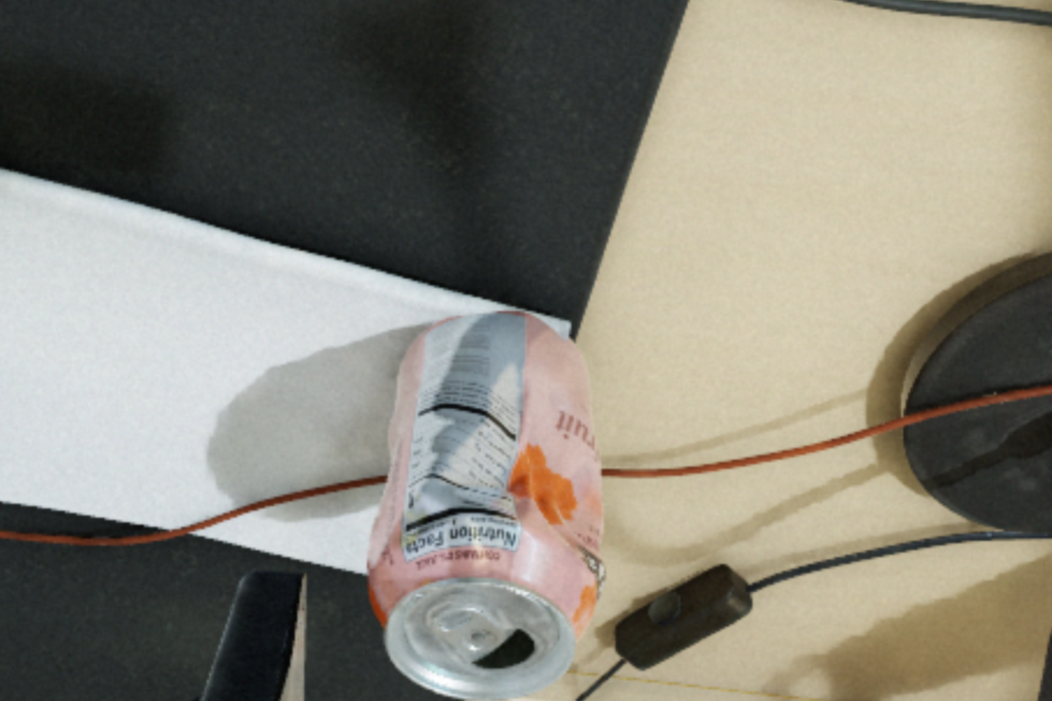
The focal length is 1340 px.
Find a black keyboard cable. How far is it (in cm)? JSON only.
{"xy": [1046, 19], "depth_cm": 38.4}
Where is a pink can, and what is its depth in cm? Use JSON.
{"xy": [465, 548], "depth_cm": 36.3}
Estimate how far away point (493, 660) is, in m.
0.40
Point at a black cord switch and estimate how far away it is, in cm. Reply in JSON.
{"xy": [711, 588], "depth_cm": 52.8}
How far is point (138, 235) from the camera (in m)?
0.43
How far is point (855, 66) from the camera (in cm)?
40.0
